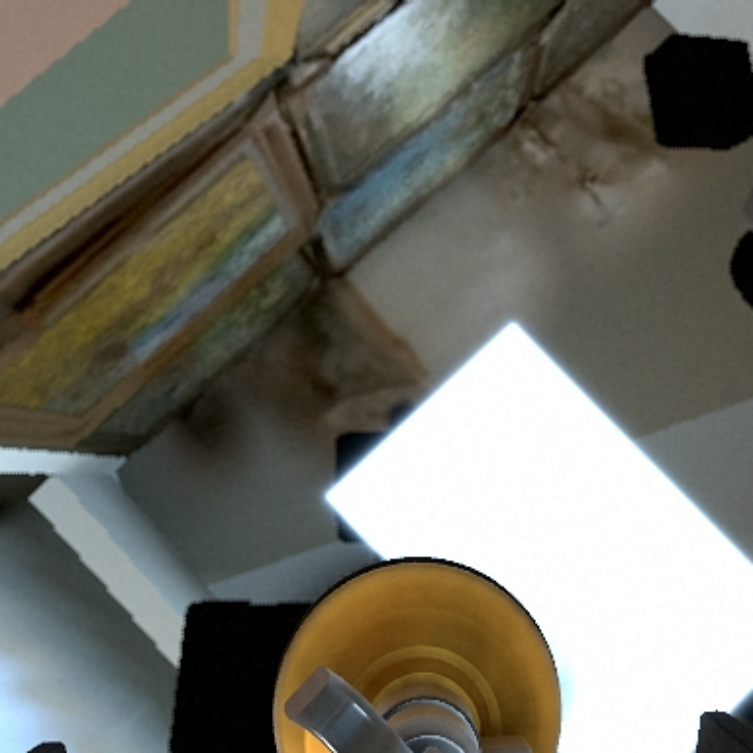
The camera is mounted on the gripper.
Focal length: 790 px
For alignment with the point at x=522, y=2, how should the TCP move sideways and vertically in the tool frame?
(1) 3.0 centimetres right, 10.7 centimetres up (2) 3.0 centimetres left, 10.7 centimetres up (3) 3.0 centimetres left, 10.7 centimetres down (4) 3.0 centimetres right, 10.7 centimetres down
1
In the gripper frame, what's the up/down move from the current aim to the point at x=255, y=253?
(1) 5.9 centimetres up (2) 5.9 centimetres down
1
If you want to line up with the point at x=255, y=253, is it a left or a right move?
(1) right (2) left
2
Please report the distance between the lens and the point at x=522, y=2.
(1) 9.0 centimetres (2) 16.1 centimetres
2
